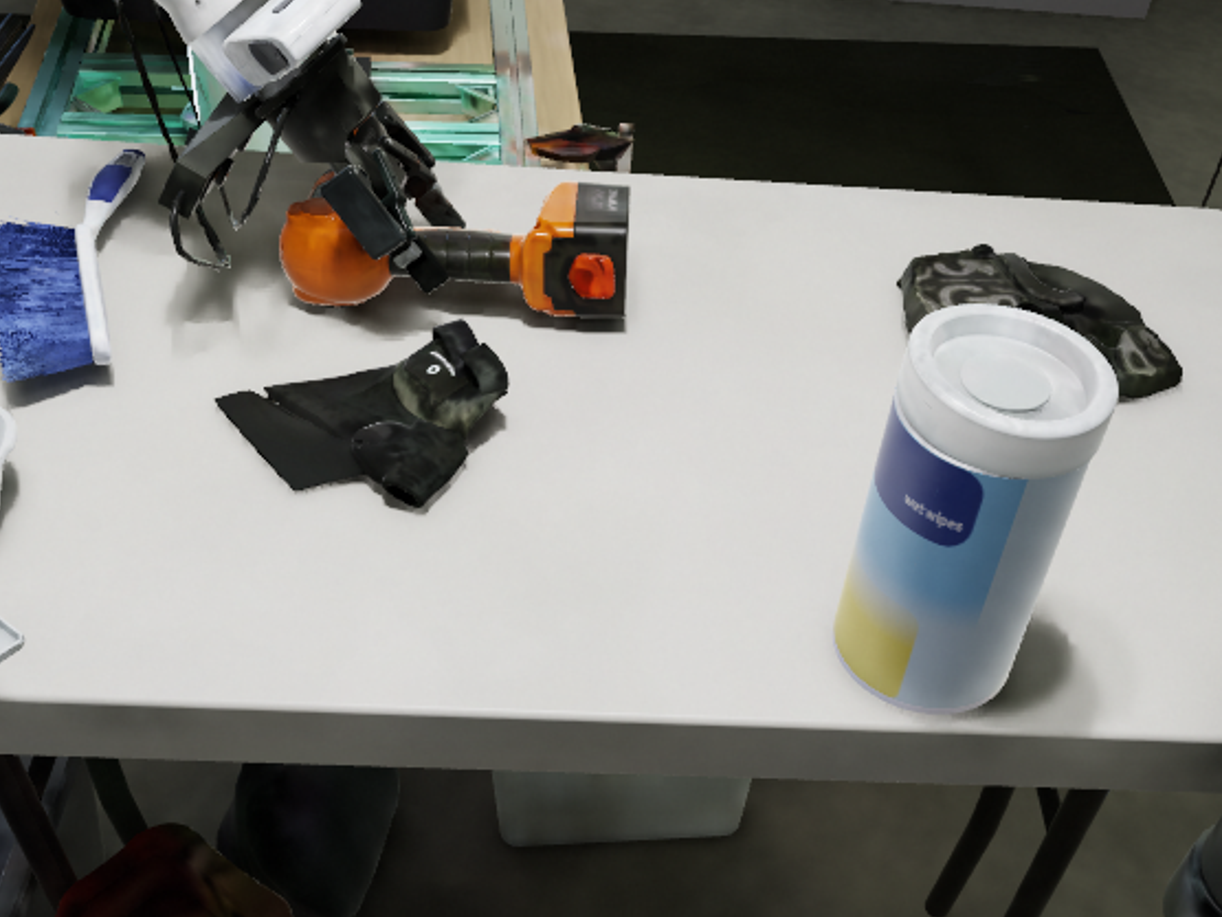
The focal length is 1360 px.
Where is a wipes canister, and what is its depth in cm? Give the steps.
Position in the image: (911, 632)
Edge pixels: (857, 532), (1037, 601)
Size in pixels = √((1037 - 857)² + (601 - 532)²) = 193 px
Physical size ≈ 10.6 cm
Distance from the camera = focal length × physical size / size in pixels = 1360 × 10.6 / 193 = 74.7 cm
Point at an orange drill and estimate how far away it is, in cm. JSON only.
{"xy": [543, 264], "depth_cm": 98.4}
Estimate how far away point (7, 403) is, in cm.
92.3
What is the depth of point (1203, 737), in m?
0.806
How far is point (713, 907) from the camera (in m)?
1.702
